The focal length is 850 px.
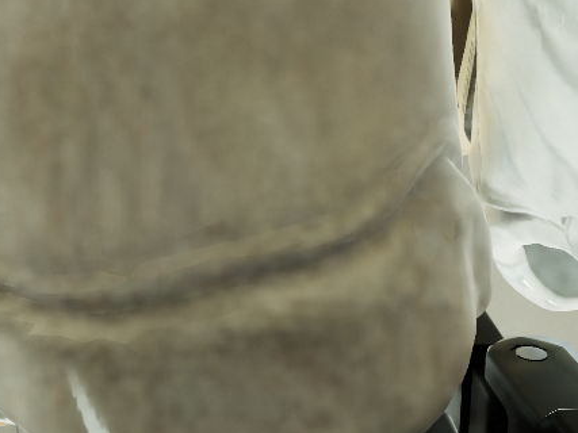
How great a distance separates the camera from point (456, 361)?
91 millimetres

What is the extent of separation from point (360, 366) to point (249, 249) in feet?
0.05

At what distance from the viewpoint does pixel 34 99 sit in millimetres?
86

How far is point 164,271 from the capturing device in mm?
83

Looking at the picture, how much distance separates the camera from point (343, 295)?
0.278 ft

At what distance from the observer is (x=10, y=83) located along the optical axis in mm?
87

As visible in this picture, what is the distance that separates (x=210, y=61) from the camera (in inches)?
3.34

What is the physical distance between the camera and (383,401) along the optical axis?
0.09 m

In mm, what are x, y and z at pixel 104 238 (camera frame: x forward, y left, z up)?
(84, 19, -2)

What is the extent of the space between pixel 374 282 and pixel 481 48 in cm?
18.7

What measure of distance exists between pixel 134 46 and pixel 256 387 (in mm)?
36

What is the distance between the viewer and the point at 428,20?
100 millimetres

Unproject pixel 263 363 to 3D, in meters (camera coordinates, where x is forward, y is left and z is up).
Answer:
(0.083, 0.003, -0.015)

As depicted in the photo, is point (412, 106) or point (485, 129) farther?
point (485, 129)

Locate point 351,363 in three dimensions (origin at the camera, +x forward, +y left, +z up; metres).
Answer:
(0.085, -0.006, -0.015)

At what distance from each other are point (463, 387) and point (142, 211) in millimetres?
70

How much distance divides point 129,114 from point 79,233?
1.3 cm

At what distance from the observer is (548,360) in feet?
0.40

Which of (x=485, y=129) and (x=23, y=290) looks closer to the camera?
(x=23, y=290)

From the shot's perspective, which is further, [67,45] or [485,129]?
[485,129]
